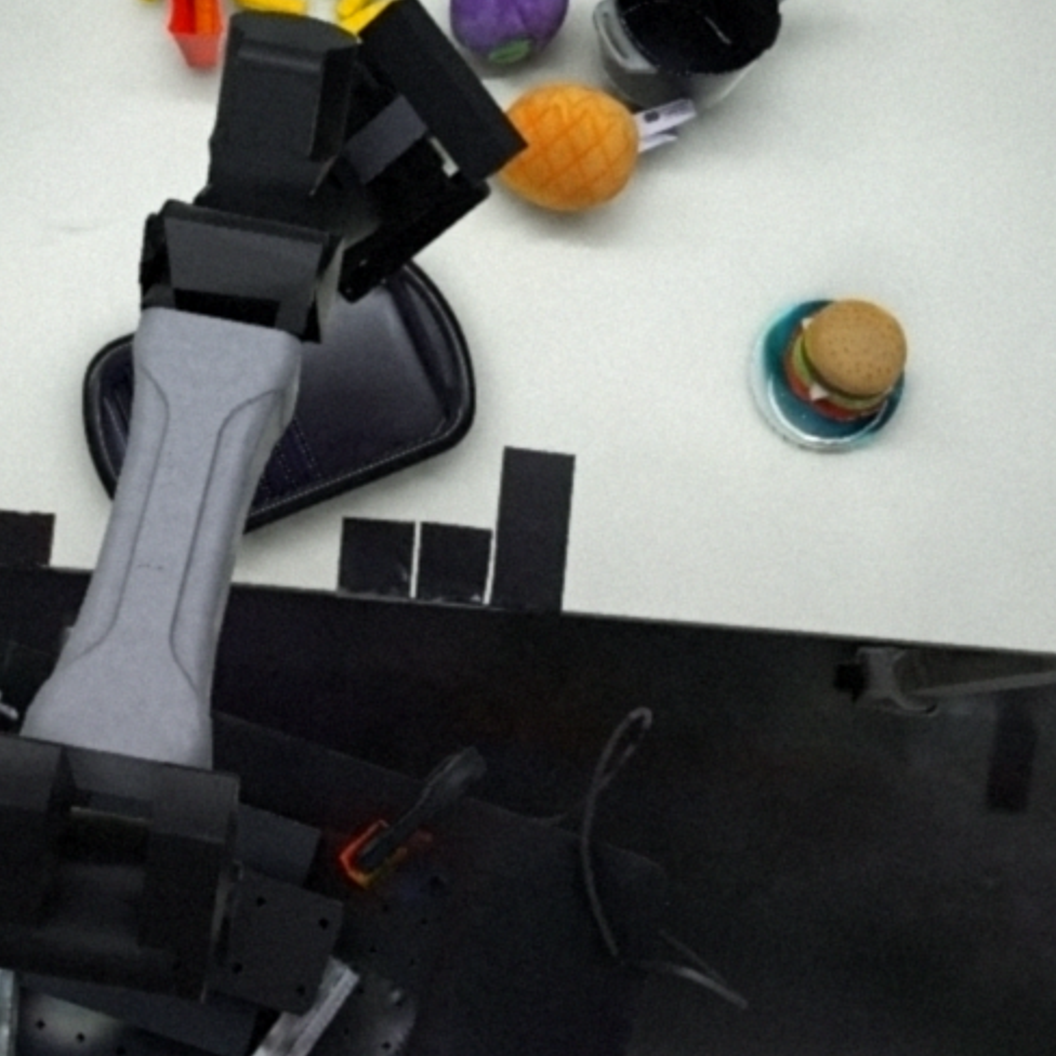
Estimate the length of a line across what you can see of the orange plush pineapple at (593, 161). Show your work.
Actual size: about 7.7 cm
Edges: (587, 207), (603, 93)
Size in the image = sqrt((603 - 587)^2 + (207 - 93)^2) = 115 px
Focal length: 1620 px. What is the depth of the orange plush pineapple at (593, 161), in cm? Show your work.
Depth = focal length * actual size / size in the image = 1620 * 7.7 / 115 = 108.5 cm
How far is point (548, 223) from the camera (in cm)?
114.5
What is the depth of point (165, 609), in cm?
58.4
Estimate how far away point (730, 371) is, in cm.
113.2
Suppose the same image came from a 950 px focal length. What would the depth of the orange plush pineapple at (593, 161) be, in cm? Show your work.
Depth = focal length * actual size / size in the image = 950 * 7.7 / 115 = 63.6 cm
